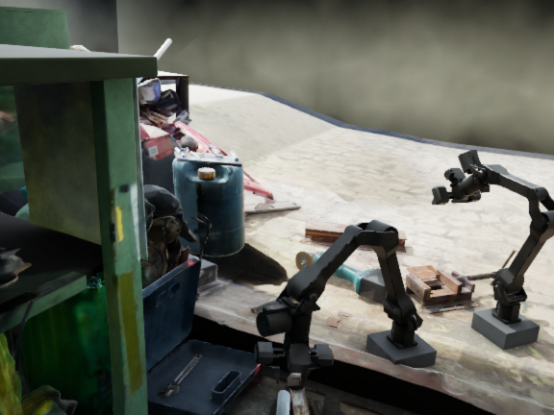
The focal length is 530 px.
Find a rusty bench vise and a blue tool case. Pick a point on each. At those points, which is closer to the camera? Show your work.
Rusty bench vise: at (431, 295), depth ≈ 182.5 cm
Blue tool case: at (203, 387), depth ≈ 137.9 cm
Depths: 137.9 < 182.5
Closer to the camera: blue tool case
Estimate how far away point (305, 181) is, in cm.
318.8
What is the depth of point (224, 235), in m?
2.029
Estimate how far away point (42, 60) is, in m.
0.711
